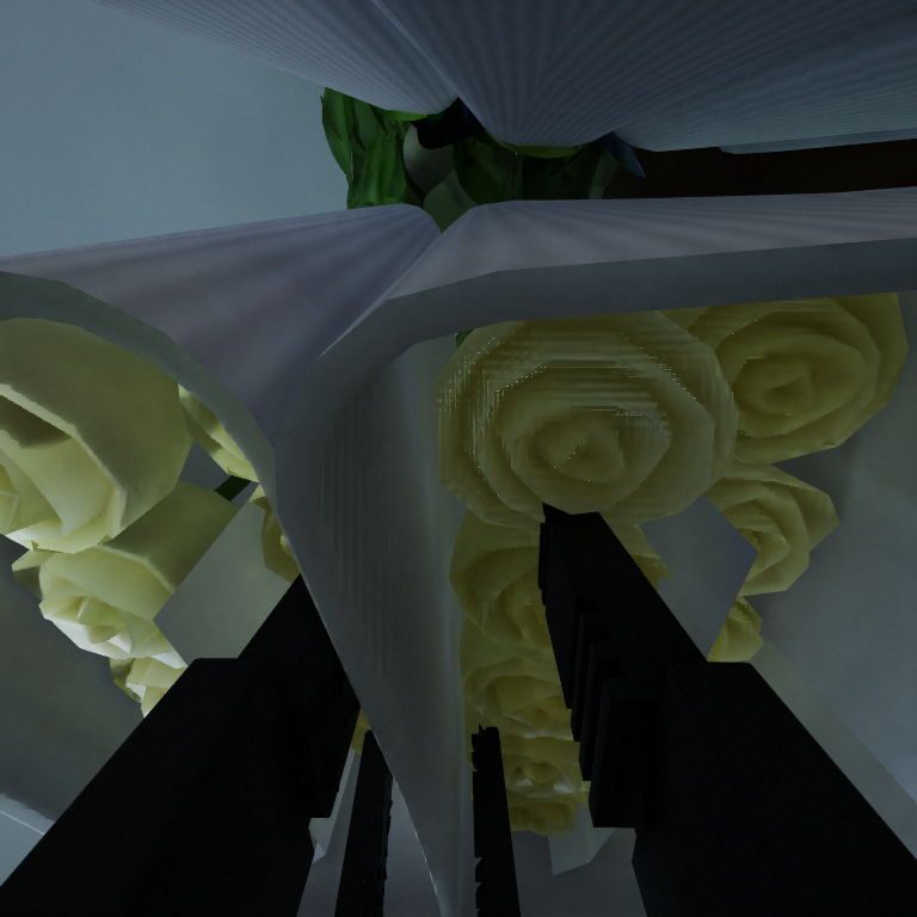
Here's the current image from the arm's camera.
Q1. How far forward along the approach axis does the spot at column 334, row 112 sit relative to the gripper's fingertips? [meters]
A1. 0.224 meters

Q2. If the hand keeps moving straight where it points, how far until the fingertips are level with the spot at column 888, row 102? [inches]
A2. 2.3 inches

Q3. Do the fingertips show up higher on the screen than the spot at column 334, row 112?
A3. No

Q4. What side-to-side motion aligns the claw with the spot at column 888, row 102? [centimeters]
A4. Right by 9.2 centimeters

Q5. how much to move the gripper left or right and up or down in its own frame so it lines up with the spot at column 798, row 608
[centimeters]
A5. Right by 7.7 centimeters and down by 3.0 centimeters

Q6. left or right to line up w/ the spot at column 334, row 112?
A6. Left

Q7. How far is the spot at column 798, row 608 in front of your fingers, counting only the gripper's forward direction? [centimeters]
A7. 2.2 centimeters

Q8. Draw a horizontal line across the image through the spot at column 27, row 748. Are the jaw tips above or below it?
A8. Above

